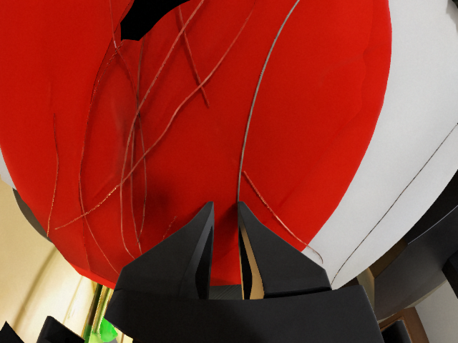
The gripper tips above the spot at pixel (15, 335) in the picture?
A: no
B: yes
B

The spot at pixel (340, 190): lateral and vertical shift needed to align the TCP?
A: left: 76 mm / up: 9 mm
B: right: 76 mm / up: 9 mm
B

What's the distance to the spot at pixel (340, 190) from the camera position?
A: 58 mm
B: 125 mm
B

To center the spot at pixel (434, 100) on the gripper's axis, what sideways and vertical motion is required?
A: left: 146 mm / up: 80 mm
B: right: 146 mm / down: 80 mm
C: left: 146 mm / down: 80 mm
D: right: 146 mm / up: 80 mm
D

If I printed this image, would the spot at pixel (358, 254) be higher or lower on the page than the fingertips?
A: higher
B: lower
B

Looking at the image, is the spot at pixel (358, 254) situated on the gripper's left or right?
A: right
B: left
A

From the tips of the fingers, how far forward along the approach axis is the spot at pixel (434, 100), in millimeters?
7 mm

